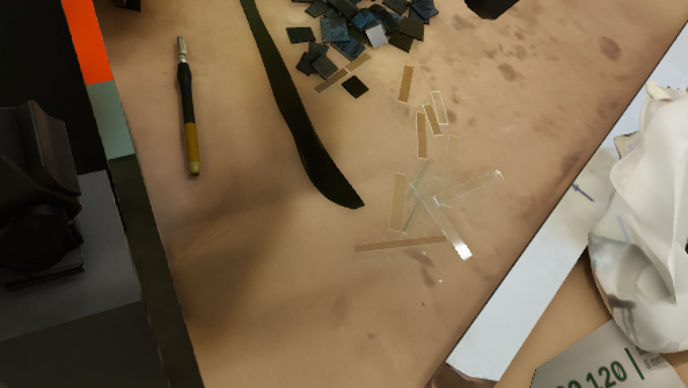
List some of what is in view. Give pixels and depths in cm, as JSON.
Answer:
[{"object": "thin tan strip", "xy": [358, 248], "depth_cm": 60.4}, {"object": "crumpled plastic bag", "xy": [660, 296], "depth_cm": 58.0}, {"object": "long dark strip", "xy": [343, 194], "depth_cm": 63.1}, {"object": "long straightedge", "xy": [473, 354], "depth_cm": 54.8}]

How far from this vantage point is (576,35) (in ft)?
2.709

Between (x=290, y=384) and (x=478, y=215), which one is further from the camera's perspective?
(x=478, y=215)

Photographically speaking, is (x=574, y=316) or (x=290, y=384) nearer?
(x=290, y=384)

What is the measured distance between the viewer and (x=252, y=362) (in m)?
0.534

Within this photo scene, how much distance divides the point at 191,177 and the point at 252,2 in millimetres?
251

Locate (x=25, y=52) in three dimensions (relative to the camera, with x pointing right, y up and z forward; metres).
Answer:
(-0.435, 0.193, 0.859)

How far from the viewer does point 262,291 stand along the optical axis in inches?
22.35

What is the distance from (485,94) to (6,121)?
51.9 centimetres

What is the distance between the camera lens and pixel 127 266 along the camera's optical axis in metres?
0.559

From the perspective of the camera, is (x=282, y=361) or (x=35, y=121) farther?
(x=282, y=361)

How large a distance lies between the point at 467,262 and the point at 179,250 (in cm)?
28.6

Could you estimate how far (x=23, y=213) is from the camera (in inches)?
16.76

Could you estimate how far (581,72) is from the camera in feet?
2.600

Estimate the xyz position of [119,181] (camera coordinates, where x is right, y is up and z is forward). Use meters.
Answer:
(-0.522, 0.029, 1.448)

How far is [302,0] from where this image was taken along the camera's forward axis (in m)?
0.753

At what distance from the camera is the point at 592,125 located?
2.459 ft

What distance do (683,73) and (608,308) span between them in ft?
1.216
